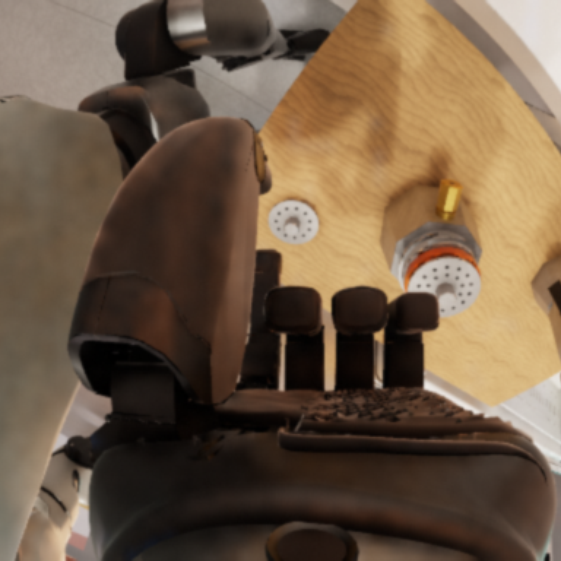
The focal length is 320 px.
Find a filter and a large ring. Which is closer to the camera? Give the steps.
Filter: pixel (295, 222), depth: about 25.0 cm
Large ring: pixel (422, 257), depth: about 19.2 cm
Compare the depths: 19.2 < 25.0
Closer to the camera: large ring
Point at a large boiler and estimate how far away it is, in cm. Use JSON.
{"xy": [417, 233], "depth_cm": 20.3}
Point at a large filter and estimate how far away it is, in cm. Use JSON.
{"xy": [463, 288], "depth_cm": 19.2}
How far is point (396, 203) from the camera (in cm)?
23.1
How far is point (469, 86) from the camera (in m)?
0.170
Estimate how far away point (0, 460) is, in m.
0.077
